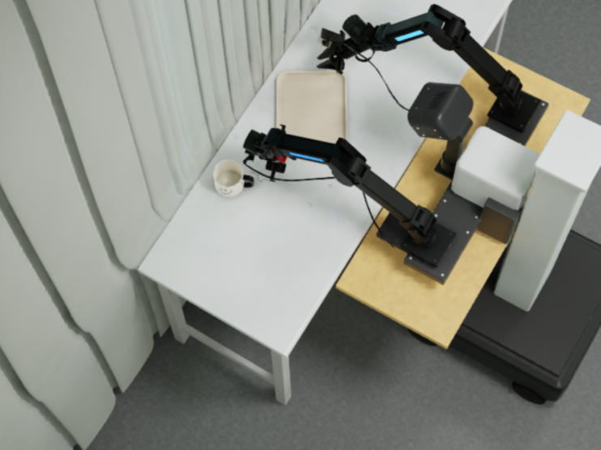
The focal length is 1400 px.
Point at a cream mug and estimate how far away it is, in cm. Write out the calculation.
Location: (225, 181)
Edge pixels: (216, 165), (241, 190)
Size in the image = √((241 − 216)² + (190 − 165)²) = 35 px
Actual size ≈ 11.4 cm
Distance = focal length × actual size ÷ size in the image = 1400 × 11.4 ÷ 35 = 456.0 cm
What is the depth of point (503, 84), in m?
4.106
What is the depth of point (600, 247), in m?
4.707
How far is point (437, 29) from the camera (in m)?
3.999
